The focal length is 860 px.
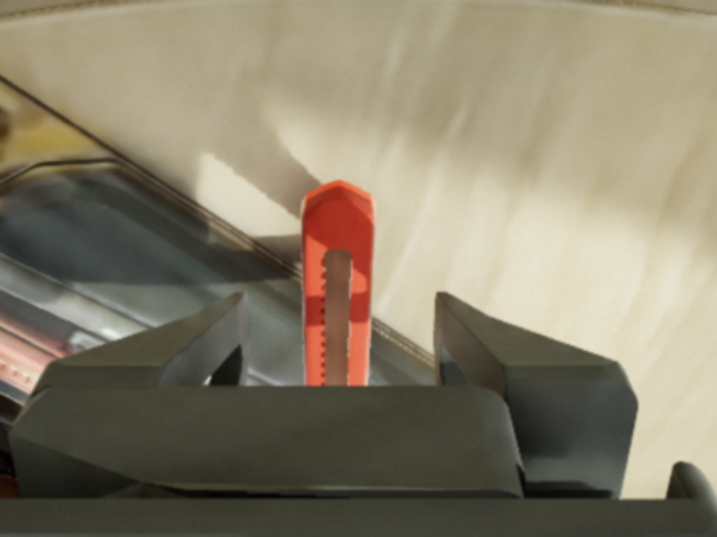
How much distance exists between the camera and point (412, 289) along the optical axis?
0.236m

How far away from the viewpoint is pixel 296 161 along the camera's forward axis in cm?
20.6

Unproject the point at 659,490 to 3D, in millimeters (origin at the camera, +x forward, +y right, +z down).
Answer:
(305, 106, 79)

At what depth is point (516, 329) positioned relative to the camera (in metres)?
0.156

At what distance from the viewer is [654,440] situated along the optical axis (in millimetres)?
284

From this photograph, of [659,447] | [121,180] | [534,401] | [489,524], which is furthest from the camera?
[659,447]

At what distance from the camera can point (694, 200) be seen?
0.706 feet

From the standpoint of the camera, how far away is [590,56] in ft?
0.615

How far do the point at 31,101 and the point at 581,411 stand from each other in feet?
0.449

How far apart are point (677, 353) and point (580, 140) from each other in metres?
0.087

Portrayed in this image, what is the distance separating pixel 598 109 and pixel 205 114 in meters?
0.090

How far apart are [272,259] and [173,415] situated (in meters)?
0.104

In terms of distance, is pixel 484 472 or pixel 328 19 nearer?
pixel 484 472

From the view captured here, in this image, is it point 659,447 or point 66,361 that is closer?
point 66,361

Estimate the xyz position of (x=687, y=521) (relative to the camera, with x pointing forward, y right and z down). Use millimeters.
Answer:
(103, 40, 30)

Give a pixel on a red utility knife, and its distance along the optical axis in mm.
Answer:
(348, 227), 194 mm

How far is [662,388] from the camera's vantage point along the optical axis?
0.266m

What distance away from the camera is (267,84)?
0.629 feet
